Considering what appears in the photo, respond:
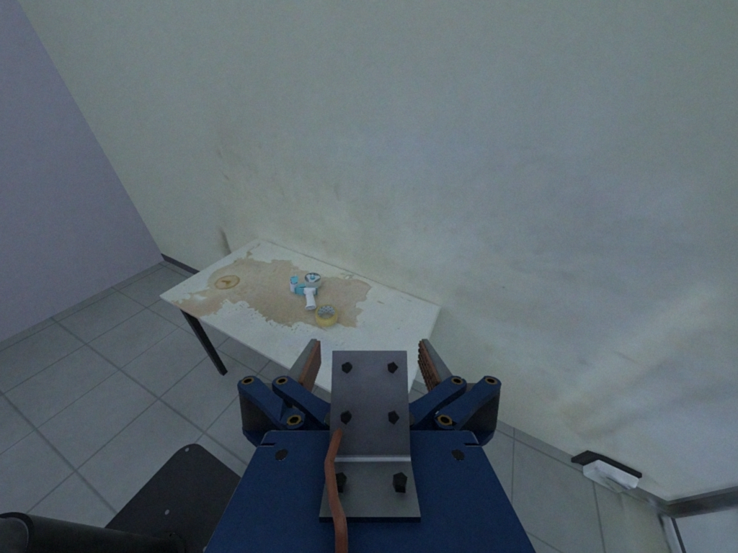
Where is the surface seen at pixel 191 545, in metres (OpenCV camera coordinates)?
(-0.588, 0.891, 0.825)

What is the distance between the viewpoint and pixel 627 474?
1266 millimetres

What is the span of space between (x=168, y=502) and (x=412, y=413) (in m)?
1.320

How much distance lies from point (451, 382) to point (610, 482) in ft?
6.400

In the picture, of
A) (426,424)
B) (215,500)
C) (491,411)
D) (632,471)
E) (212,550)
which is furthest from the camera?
(632,471)

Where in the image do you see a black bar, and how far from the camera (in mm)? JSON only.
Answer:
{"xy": [584, 458], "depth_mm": 1344}

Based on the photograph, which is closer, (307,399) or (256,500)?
(256,500)

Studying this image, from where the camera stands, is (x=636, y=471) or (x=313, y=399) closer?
(x=313, y=399)

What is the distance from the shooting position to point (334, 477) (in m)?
0.071

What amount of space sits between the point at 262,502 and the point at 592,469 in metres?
1.982

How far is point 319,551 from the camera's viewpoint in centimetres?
6.1

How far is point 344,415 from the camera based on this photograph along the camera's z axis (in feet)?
0.274

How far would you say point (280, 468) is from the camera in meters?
0.082

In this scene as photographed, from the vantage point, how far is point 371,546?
62 mm

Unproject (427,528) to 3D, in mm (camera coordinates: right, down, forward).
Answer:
(15, 66, 65)

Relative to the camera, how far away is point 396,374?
0.290ft

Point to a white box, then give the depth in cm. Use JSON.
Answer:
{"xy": [618, 476], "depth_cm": 125.9}

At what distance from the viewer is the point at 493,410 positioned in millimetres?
133

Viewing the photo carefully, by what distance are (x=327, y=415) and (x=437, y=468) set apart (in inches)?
1.93
